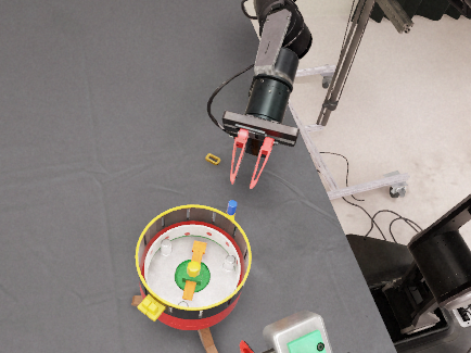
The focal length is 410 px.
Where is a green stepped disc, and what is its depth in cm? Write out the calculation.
Location: (185, 272)
Edge pixels: (174, 276), (209, 276)
Apparent size = 209 - 174 = 35 px
True size ≈ 4.8 cm
Depth = focal length × true size / apparent size = 410 × 4.8 / 35 = 56.2 cm
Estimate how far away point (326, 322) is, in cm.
70.2
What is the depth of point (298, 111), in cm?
230.1
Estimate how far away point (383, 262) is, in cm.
145.1
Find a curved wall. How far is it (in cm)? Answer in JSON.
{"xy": [156, 311], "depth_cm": 47.3}
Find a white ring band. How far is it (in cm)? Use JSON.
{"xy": [207, 234], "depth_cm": 59.4}
